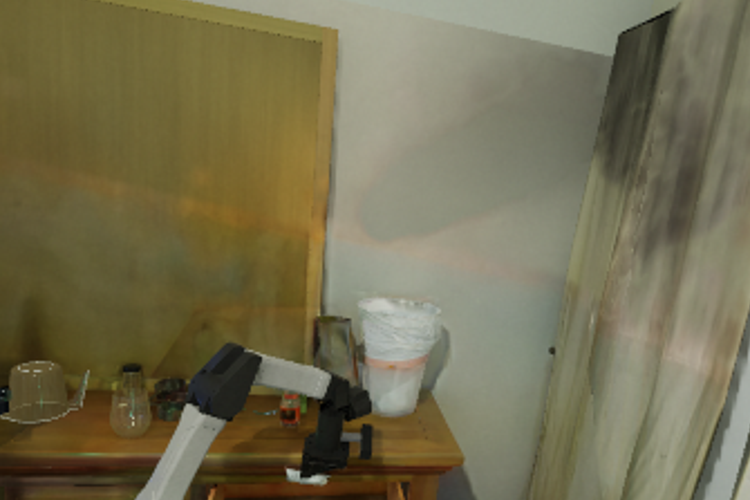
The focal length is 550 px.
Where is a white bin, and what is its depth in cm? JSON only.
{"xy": [397, 326], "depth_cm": 155.1}
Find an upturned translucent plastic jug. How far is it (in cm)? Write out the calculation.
Pixel: (36, 386)
Edges: (38, 421), (52, 363)
Span in pixels = sqrt((52 - 38)^2 + (421 - 363)^2) = 60 px
Real span: about 14.6 cm
Depth = focal length * real span / span in pixels = 550 * 14.6 / 60 = 133.8 cm
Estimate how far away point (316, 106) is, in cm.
159.2
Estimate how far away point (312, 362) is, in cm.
173.3
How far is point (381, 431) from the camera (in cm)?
157.4
